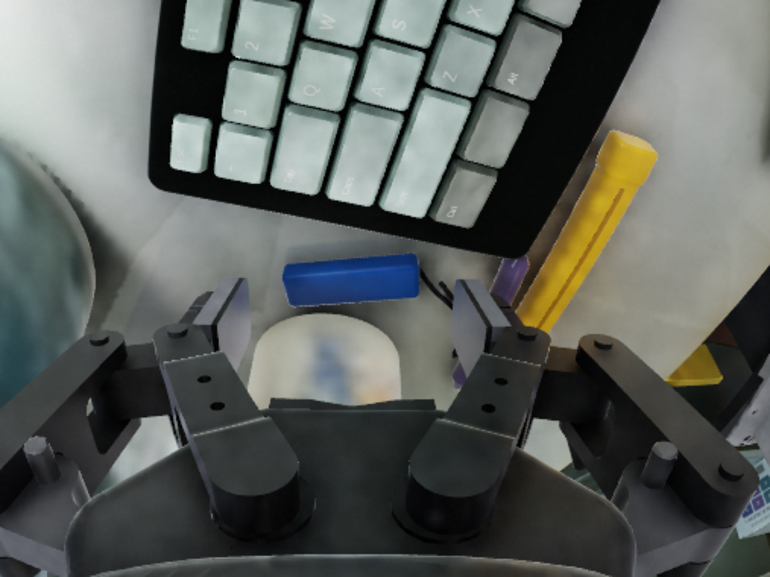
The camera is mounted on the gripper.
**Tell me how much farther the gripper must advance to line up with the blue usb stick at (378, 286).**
1.8 cm

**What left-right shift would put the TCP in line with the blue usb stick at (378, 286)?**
1.0 cm to the right

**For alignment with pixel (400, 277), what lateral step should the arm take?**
1.7 cm to the right

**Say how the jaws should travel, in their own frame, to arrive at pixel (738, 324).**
28.0 cm to the right, 6.7 cm down and 10.1 cm forward

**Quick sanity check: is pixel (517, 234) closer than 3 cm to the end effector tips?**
nope

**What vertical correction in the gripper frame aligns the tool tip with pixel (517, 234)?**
2.2 cm up

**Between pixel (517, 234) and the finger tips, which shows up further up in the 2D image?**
pixel (517, 234)

